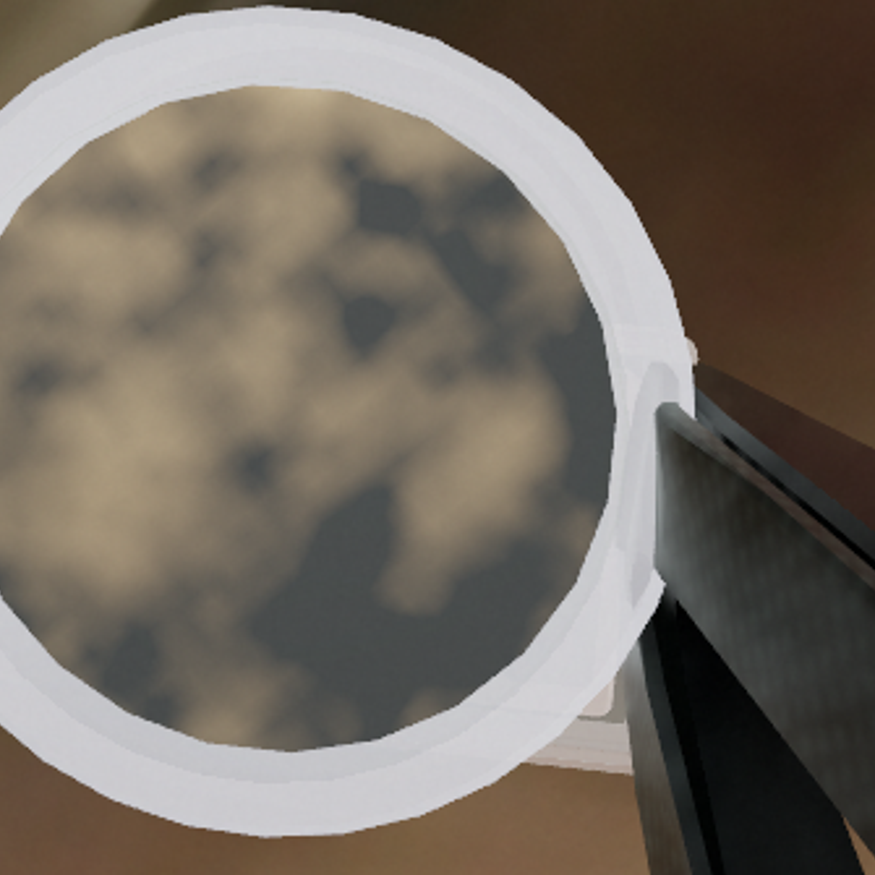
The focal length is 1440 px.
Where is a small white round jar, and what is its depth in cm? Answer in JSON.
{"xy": [108, 766], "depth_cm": 7.9}
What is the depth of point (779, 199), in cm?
19.1
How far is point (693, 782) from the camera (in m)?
0.08
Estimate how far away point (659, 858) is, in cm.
7.8
